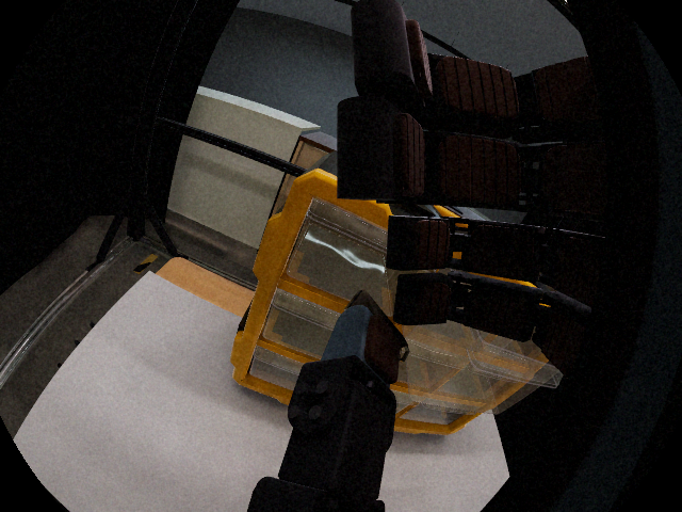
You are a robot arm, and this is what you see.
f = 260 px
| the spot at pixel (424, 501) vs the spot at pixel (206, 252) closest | spot at pixel (424, 501) |
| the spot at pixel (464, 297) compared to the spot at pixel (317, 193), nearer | spot at pixel (464, 297) |
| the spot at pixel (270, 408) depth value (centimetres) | 31.9 |
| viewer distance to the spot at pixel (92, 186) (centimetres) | 99.9 |
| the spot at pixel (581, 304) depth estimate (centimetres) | 6.6 |
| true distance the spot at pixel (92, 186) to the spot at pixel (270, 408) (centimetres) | 166.9 |
